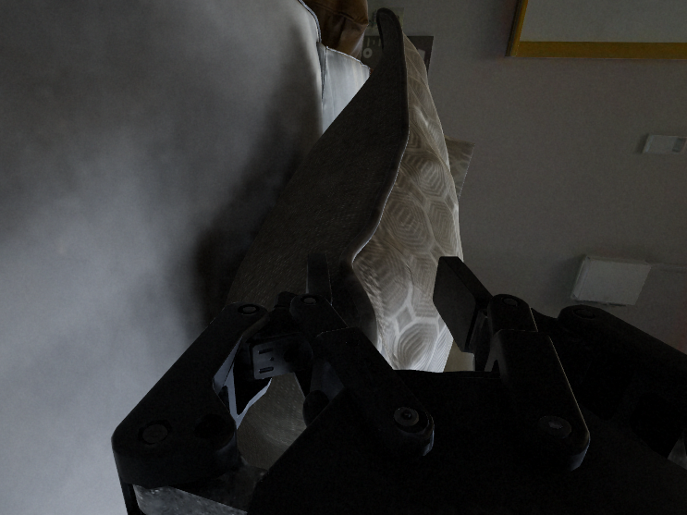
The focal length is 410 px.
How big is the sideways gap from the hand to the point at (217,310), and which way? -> left: 8.4 centimeters
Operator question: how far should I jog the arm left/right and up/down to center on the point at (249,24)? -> left: 7.2 centimeters; up: 10.8 centimeters
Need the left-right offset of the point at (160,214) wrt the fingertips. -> left: 9.0 centimeters
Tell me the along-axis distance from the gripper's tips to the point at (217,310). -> 7.2 centimeters
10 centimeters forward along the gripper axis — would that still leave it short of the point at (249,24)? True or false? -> true
